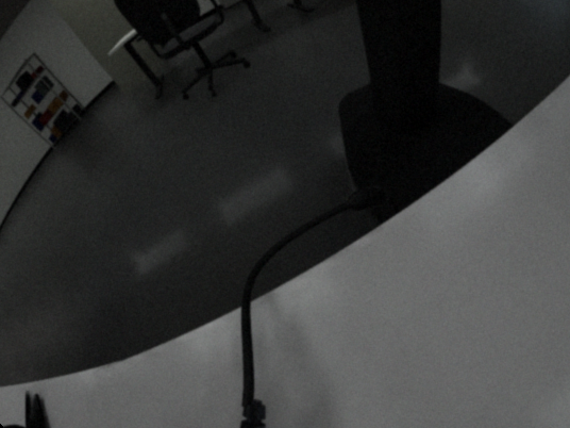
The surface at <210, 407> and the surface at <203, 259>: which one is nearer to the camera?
the surface at <210, 407>
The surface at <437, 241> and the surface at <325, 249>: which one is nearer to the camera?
the surface at <437, 241>
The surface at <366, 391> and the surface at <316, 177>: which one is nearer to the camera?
the surface at <366, 391>
